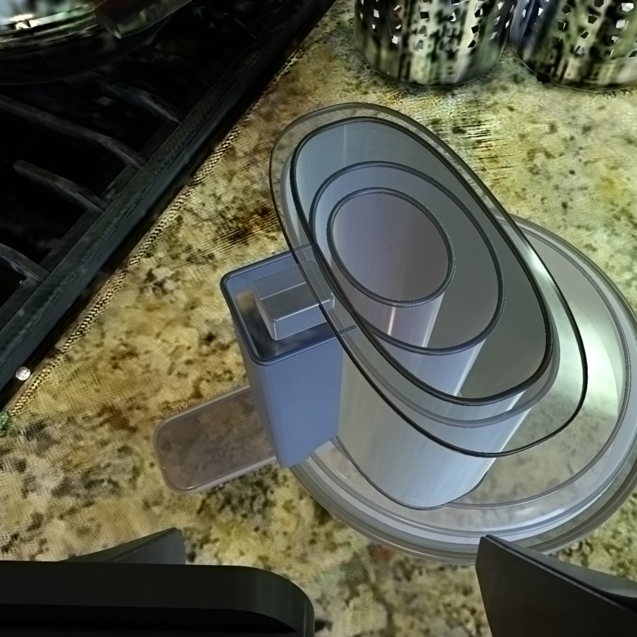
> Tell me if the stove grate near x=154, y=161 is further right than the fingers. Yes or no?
No
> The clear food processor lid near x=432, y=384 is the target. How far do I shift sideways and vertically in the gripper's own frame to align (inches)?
Shift 1.2 inches right and 0.7 inches up.
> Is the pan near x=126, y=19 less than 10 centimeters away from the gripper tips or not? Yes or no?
No
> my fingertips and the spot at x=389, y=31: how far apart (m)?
approx 0.384 meters
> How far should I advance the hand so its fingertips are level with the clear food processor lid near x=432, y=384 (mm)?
Roughly 44 millimeters.
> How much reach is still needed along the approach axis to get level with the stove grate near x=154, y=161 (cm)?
29.5 centimeters ahead.
